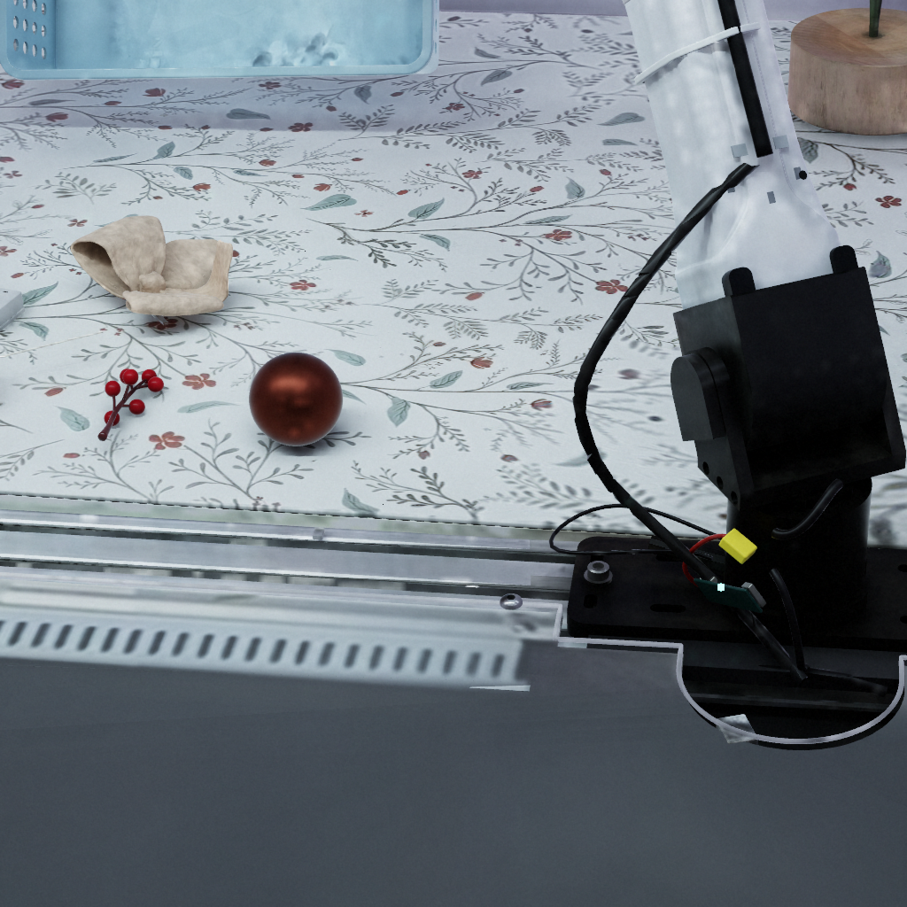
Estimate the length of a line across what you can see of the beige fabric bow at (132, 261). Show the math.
Real span ≈ 9.5 cm
Endpoints: (74, 241), (228, 295)
Span in pixels = √((228 − 74)² + (295 − 241)²) = 163 px
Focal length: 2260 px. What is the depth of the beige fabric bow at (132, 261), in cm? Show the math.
Depth = focal length × real span / span in pixels = 2260 × 9.5 / 163 = 131.7 cm
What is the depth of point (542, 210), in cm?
140.5
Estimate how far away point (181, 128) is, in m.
1.531
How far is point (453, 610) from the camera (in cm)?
103.1
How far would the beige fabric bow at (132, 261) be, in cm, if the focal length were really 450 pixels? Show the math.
Depth = focal length × real span / span in pixels = 450 × 9.5 / 163 = 26.2 cm
